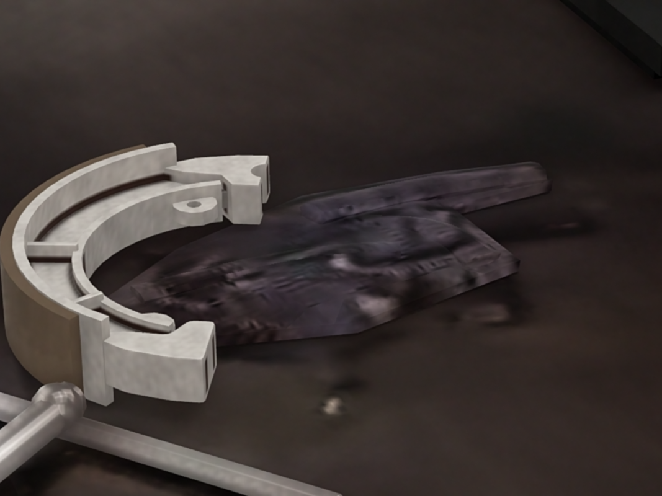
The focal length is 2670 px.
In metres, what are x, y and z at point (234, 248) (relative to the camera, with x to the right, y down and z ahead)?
(-0.027, 0.000, 0.751)

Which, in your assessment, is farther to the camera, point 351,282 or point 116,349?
point 351,282

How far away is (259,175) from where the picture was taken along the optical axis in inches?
30.34

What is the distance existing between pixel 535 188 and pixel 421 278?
7.2 cm

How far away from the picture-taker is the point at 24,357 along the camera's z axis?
0.699 m

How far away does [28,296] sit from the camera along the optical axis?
2.250ft

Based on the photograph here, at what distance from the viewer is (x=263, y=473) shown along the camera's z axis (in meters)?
0.640

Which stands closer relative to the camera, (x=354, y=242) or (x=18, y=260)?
(x=18, y=260)

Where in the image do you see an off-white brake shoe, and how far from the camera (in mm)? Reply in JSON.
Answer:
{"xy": [64, 300], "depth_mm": 682}

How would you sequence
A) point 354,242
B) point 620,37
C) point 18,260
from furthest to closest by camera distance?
point 620,37, point 354,242, point 18,260

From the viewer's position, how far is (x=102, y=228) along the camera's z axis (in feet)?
2.420

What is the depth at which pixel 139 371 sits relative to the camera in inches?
26.48

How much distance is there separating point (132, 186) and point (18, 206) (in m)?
0.043

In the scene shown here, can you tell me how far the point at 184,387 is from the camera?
0.671m

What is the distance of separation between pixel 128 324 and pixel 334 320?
2.35 inches

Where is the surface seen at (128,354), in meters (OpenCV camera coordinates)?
(-0.051, 0.027, 0.671)

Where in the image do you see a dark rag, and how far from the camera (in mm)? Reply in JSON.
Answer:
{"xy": [352, 235], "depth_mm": 756}

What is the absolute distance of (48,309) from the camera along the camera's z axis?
0.679m

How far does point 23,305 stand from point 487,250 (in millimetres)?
136
